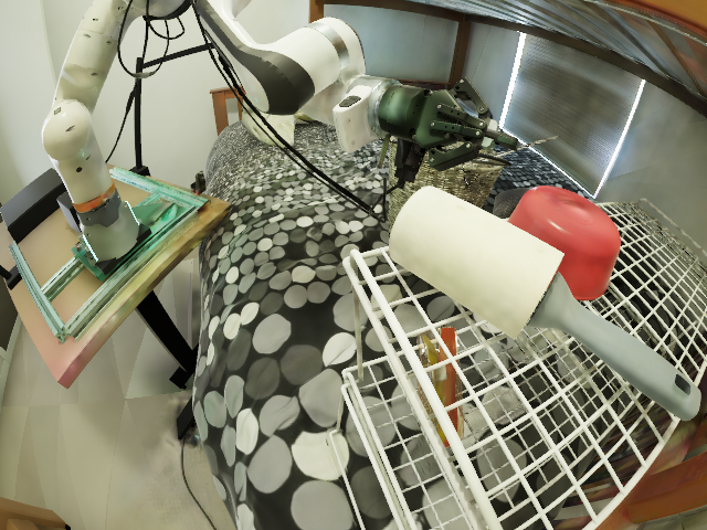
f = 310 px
The z-distance from the camera to the white lint roller at <495, 262> is 0.153 m.
The camera sees point <492, 77> at a depth of 1.537 m.
From the camera's viewpoint, the farther of point <439, 402> and point <296, 433> is point <296, 433>.
The photo places point <182, 152> at a depth of 1.669 m.
In camera coordinates, point <562, 61> has a depth of 1.012 m.
The depth of point <424, 6> is 1.332 m.
The camera is separated from point <132, 454> by 0.913 m.
